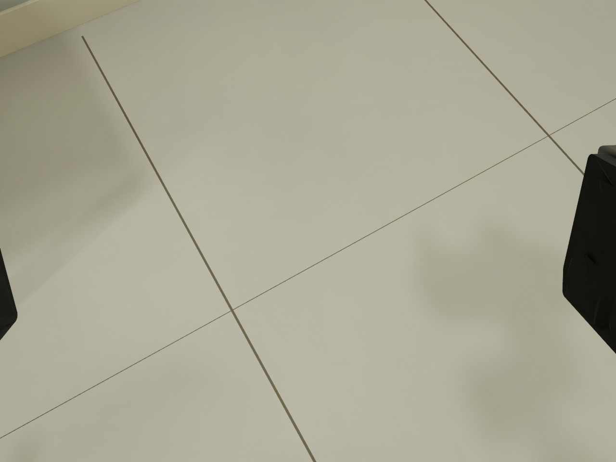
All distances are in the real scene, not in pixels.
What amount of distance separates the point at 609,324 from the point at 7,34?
1.088m

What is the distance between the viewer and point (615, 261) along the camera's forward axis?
72 millimetres

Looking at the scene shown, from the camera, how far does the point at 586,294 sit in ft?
0.260

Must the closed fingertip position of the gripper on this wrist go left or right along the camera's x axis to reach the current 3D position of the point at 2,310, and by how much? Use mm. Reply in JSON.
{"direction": "left", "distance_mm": 43}

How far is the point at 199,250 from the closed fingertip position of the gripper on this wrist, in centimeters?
75.1

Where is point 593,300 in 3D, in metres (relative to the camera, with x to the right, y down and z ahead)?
(0.042, 0.010, 0.078)

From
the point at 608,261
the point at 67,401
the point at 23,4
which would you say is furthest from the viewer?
the point at 23,4

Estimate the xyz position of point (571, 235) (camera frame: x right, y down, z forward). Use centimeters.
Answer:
(4.1, 0.1, 8.3)

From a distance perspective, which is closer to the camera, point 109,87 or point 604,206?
point 604,206

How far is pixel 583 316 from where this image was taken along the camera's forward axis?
8.1 centimetres

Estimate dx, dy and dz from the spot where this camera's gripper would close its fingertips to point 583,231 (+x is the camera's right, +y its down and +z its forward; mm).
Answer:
(44, -1, -3)

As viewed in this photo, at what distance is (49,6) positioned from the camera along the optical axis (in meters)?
0.933

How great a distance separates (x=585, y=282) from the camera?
7.9 cm

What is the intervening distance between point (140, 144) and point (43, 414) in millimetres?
435

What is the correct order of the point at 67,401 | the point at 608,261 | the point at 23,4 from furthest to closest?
1. the point at 23,4
2. the point at 67,401
3. the point at 608,261

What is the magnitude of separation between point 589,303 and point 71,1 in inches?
42.06

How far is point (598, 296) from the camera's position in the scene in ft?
0.251

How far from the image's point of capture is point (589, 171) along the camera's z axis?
3.02 inches

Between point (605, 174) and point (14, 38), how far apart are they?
1088mm

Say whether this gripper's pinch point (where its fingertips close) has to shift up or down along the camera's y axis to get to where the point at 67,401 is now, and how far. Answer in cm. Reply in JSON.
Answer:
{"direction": "down", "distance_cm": 22.9}

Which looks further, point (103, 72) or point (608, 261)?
point (103, 72)

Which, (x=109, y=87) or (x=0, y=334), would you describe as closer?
(x=0, y=334)

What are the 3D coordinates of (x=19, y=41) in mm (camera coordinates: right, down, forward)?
(-516, -339, 955)

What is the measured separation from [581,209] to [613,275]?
0.012m

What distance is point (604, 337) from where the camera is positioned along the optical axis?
75 mm

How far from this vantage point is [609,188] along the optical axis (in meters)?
0.072
